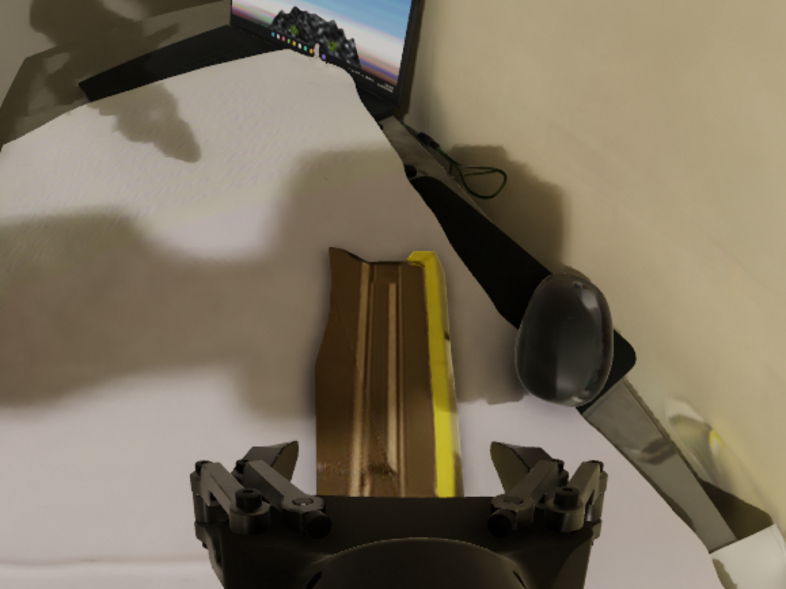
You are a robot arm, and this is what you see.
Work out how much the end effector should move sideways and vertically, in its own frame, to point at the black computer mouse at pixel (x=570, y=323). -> 0.101 meters right, 0.053 meters up
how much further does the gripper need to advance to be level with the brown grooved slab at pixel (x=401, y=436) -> roughly 0.029 meters
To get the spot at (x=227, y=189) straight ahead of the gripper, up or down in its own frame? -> up
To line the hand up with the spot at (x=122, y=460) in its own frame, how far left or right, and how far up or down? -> 0.149 meters left, 0.022 meters down
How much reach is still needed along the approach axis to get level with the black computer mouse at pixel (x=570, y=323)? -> roughly 0.046 meters
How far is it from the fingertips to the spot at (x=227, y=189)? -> roughly 0.248 meters
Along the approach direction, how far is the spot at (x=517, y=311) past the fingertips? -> roughly 0.093 meters
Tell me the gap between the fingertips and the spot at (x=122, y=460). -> roughly 0.152 meters
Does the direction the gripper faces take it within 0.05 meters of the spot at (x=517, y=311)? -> no
